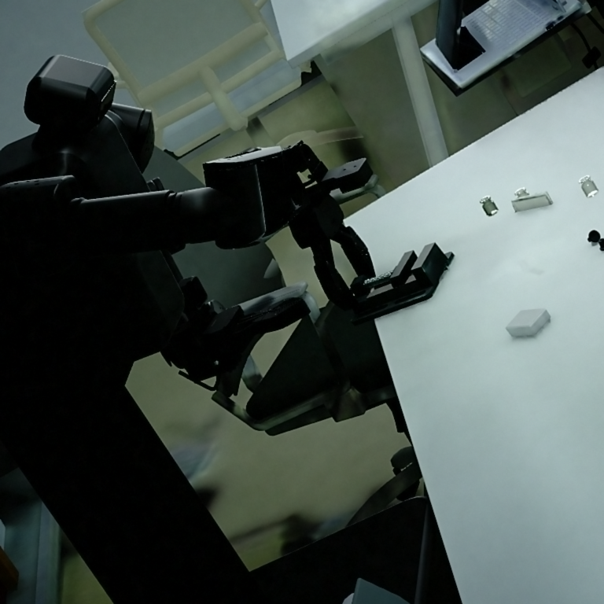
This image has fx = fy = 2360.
Which is farther from the spot the photo was taken from, the bench vise at (x=418, y=275) or the spot at (x=551, y=485)?
The bench vise at (x=418, y=275).
Quick one: depth of the white rectangular block at (x=524, y=318), in m?
3.37 m.
Taking 7 m as the threshold, is the spot at (x=96, y=65) beyond it from the camera? Answer yes or no.
No.
please estimate depth for the spot at (x=188, y=549)
In m, please.
3.87 m.
distance from camera to the spot at (x=135, y=602), in m?
3.92 m.
